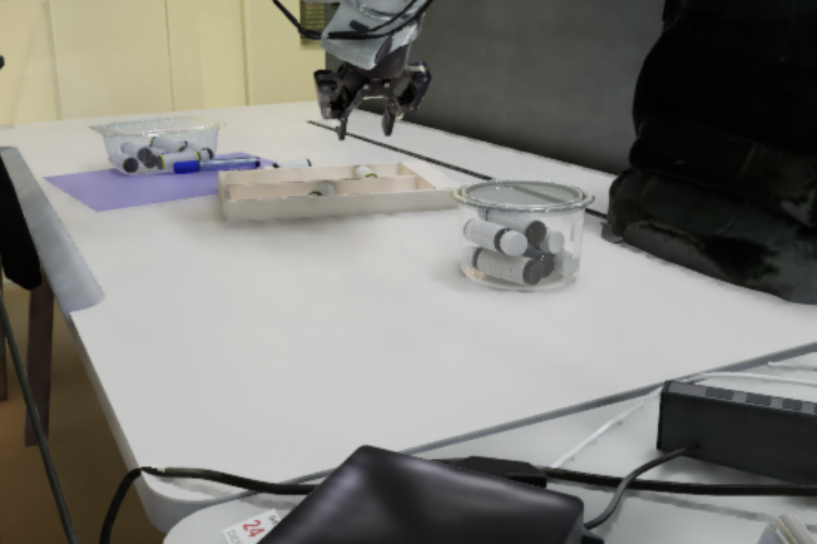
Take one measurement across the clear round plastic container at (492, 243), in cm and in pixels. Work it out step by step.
True size ≈ 10.7 cm
Edge pixels: (460, 239), (582, 242)
Size in the image = √((582 - 460)² + (242 - 239)²) = 122 px
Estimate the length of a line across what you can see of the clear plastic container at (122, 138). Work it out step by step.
True size ≈ 16.5 cm
Edge pixels: (107, 150), (216, 139)
Size in the image = √((216 - 107)² + (150 - 139)²) = 110 px
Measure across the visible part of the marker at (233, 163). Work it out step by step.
True size ≈ 9.3 cm
Edge pixels: (197, 166), (259, 161)
Size in the image = √((259 - 197)² + (166 - 161)²) = 62 px
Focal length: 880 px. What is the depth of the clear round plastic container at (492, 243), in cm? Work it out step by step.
Distance = focal length · true size / size in the image = 880 · 10.7 / 122 = 77.2 cm
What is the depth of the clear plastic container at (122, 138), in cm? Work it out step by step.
Distance = focal length · true size / size in the image = 880 · 16.5 / 110 = 132.0 cm
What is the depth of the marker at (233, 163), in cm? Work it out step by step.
Distance = focal length · true size / size in the image = 880 · 9.3 / 62 = 132.0 cm
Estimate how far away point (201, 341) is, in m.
0.678
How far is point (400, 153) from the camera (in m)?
1.433
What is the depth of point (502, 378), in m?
0.602
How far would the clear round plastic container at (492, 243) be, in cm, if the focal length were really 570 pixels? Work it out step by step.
Distance = focal length · true size / size in the image = 570 · 10.7 / 122 = 50.0 cm
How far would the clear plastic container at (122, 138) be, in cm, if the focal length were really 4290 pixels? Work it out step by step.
Distance = focal length · true size / size in the image = 4290 · 16.5 / 110 = 643.5 cm
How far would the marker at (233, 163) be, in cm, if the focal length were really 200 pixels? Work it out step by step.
Distance = focal length · true size / size in the image = 200 · 9.3 / 62 = 30.0 cm
